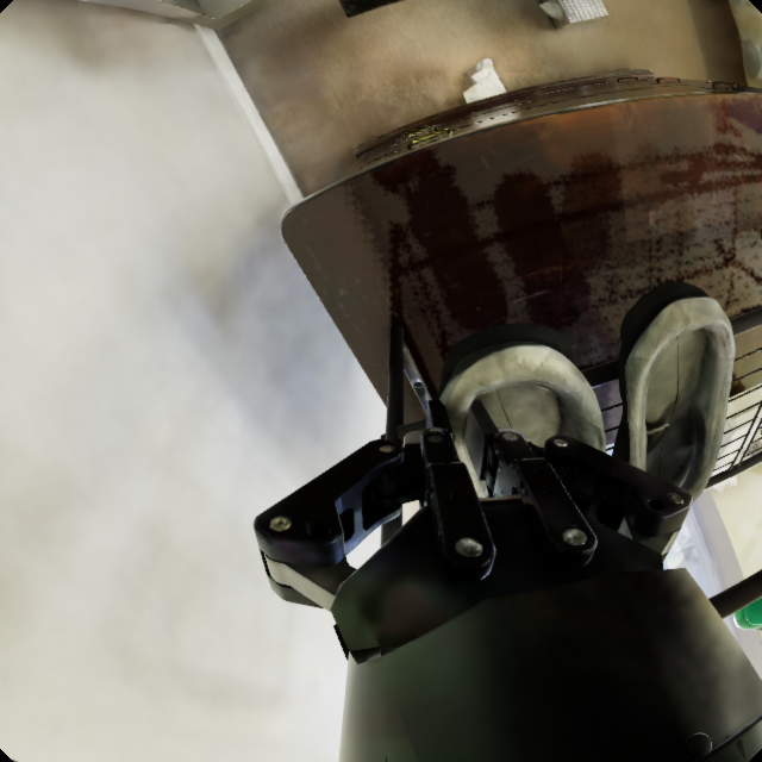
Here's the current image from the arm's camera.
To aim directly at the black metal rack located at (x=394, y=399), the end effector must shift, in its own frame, down.
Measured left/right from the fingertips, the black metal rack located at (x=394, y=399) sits 2.6 centimeters left.
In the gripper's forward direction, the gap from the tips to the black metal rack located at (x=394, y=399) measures 11.5 centimeters.
